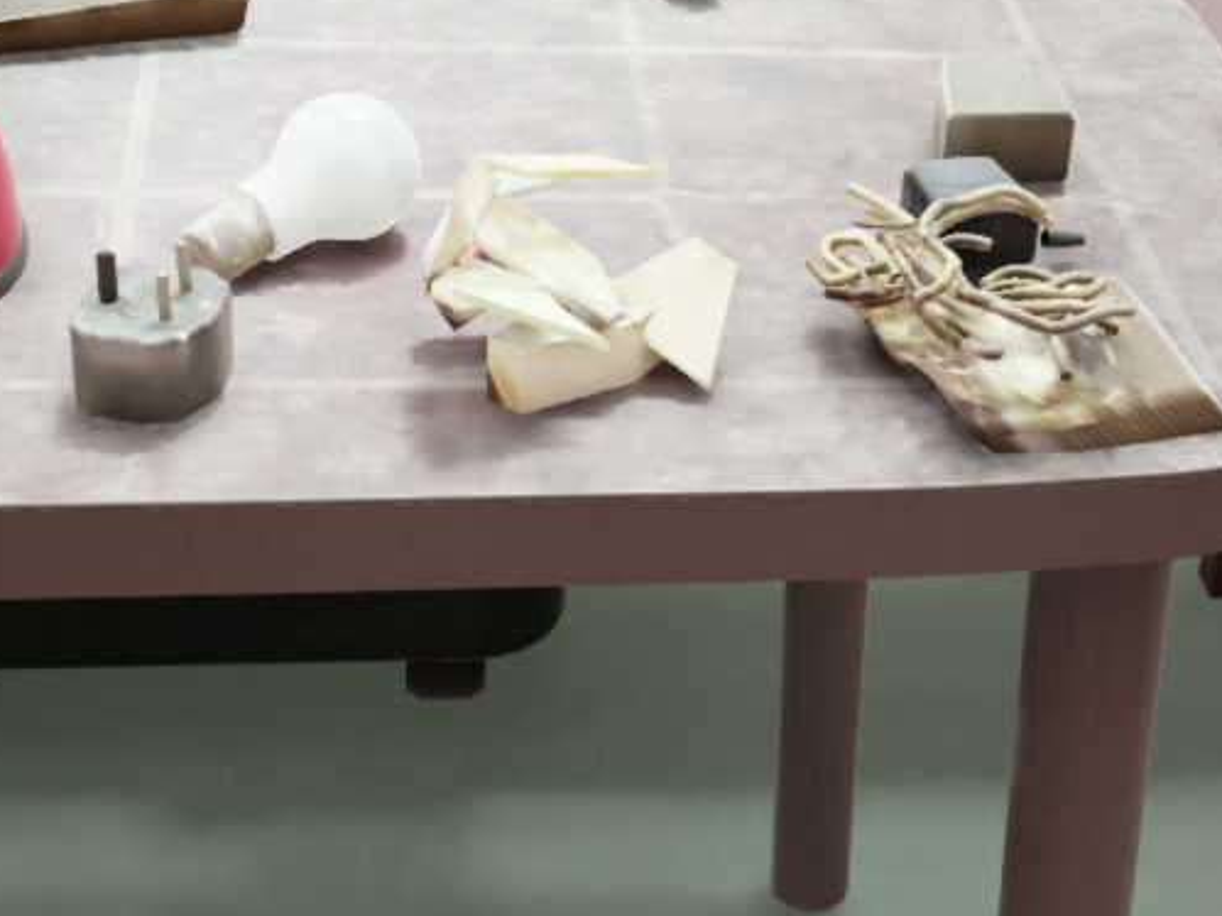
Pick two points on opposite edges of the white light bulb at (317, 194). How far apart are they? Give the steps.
Actual span ≈ 8.7 cm
Edge pixels: (236, 276), (397, 115)
Span in the image = sqrt((397 - 236)^2 + (276 - 115)^2) = 228 px
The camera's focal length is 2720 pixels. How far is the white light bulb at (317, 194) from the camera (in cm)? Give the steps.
Depth = focal length * actual span / span in the image = 2720 * 8.7 / 228 = 103.8 cm
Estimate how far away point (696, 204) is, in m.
1.103
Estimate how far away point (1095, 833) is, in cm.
108.5
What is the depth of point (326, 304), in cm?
101.2
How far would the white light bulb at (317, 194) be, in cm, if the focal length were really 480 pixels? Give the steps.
Depth = focal length * actual span / span in the image = 480 * 8.7 / 228 = 18.3 cm
